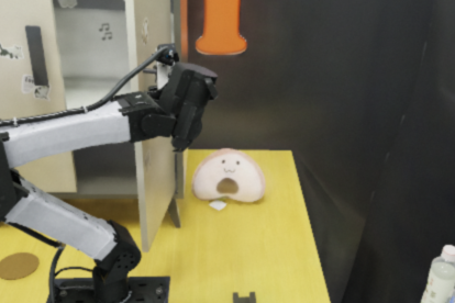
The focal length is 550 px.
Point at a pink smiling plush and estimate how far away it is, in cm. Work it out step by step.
Position in the image: (214, 181)
Edge pixels: (191, 187), (260, 169)
Size in the image = sqrt((260 - 191)^2 + (187 - 169)^2) = 71 px
True size ≈ 21.7 cm
Distance = focal length * true size / size in the image = 550 * 21.7 / 71 = 168.1 cm
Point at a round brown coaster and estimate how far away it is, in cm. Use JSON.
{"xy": [14, 266], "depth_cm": 136.5}
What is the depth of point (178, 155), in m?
1.409
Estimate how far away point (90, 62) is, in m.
1.573
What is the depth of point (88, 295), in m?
1.034
